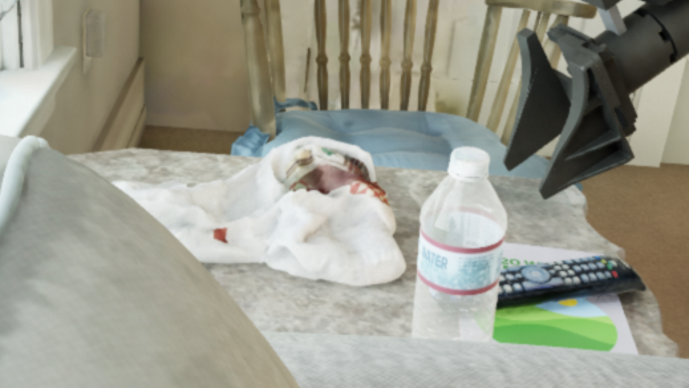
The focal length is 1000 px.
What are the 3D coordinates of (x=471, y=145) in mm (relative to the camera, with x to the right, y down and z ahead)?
(197, -75, 1557)

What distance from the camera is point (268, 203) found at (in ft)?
3.213

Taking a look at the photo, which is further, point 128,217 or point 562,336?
point 562,336

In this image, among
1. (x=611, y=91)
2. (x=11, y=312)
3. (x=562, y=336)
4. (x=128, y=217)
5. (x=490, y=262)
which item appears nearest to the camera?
(x=11, y=312)

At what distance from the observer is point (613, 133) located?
2.718ft

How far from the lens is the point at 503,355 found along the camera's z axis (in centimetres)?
56.9

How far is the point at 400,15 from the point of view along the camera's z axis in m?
2.684

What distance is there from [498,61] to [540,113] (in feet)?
6.199

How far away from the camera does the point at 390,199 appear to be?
1103mm

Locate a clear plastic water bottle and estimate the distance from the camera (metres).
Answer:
[456,251], 0.719 metres

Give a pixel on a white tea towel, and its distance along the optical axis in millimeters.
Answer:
[308,209], 959 millimeters

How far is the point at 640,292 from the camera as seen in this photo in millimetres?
961

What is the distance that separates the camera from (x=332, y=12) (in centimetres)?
267.3

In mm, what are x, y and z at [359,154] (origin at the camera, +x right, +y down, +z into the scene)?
(15, -40, 1021)

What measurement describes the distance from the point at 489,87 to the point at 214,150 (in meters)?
0.775

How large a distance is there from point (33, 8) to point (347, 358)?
1080 mm

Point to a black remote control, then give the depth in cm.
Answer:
[548, 290], 89.8 cm

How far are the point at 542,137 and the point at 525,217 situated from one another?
205 millimetres

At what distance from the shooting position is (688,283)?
2237mm

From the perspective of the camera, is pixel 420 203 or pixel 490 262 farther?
pixel 420 203
